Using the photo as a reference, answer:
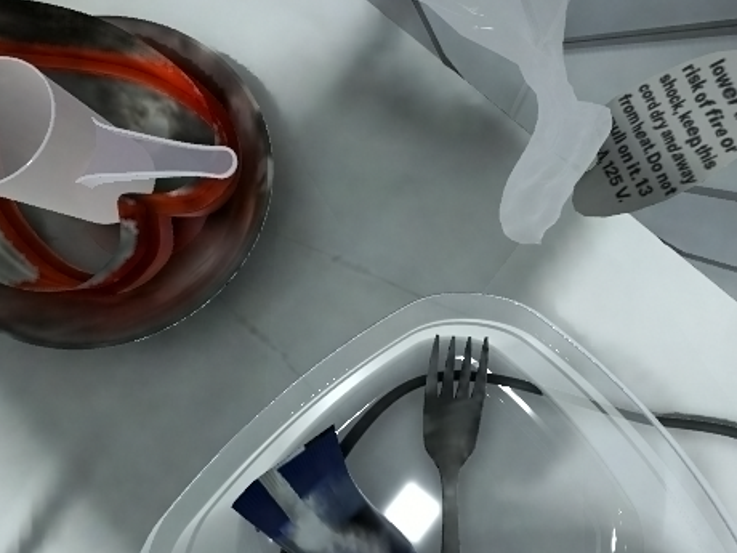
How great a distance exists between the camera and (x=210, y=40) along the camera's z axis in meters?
0.205

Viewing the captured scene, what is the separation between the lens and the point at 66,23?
0.152m

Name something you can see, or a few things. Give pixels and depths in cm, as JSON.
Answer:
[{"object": "measuring scoop", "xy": [66, 141], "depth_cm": 14.5}, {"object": "metal fork", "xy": [444, 420], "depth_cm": 15.8}]

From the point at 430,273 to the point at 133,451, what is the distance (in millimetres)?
148

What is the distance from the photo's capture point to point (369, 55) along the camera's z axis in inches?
7.71

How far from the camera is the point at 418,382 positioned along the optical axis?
0.526 feet

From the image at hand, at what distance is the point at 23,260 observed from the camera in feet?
0.550

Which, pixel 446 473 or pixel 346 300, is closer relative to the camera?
pixel 446 473

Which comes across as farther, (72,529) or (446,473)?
(72,529)

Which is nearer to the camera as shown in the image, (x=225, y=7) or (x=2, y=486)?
(x=2, y=486)

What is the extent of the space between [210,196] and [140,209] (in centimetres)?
2.5

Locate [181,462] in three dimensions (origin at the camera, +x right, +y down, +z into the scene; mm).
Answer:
(-76, 80, 174)

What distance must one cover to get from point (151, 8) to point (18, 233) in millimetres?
123

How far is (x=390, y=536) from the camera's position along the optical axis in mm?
148

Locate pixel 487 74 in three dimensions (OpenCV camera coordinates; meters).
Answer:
(0.057, -0.093, 0.173)

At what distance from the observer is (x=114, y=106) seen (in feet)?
0.637

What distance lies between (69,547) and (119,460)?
0.038m

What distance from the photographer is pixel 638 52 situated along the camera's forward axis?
0.112 metres
